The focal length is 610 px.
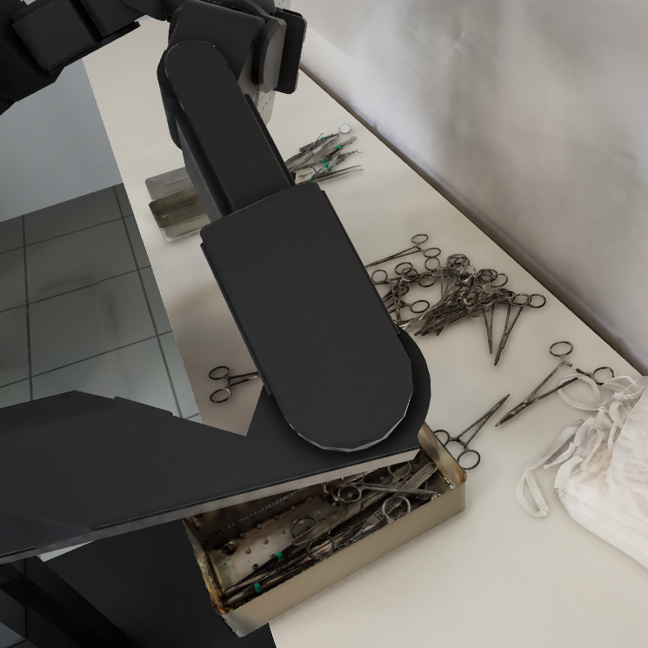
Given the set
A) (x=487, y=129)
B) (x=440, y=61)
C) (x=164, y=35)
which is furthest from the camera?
(x=164, y=35)

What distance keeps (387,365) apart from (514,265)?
23.63 inches

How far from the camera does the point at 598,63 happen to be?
2.115 ft

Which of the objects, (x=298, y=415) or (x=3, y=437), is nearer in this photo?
(x=298, y=415)

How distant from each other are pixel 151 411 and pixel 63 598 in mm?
716

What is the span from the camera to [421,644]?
519 millimetres

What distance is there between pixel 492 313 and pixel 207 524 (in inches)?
17.82

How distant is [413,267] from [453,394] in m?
0.260

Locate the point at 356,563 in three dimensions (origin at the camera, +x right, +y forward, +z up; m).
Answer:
(0.032, 0.563, -0.230)

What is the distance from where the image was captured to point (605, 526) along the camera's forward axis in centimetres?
55.4

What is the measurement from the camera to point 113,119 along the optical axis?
5.018 feet

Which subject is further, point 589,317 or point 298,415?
point 589,317

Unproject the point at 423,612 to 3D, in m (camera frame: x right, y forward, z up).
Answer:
(0.093, 0.540, -0.270)

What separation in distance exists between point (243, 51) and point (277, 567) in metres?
0.461

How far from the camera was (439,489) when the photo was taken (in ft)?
2.062

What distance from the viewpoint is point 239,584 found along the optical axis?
58.1 cm

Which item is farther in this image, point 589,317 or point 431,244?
point 431,244

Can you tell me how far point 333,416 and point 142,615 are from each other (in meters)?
0.991

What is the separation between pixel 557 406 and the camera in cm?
68.4

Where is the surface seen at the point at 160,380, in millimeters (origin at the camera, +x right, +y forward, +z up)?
(-512, 1954, -188)

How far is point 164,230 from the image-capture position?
1064 mm

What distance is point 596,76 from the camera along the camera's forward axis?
2.147 ft

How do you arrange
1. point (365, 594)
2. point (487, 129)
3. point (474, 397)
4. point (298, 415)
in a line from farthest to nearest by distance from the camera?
point (487, 129)
point (474, 397)
point (365, 594)
point (298, 415)
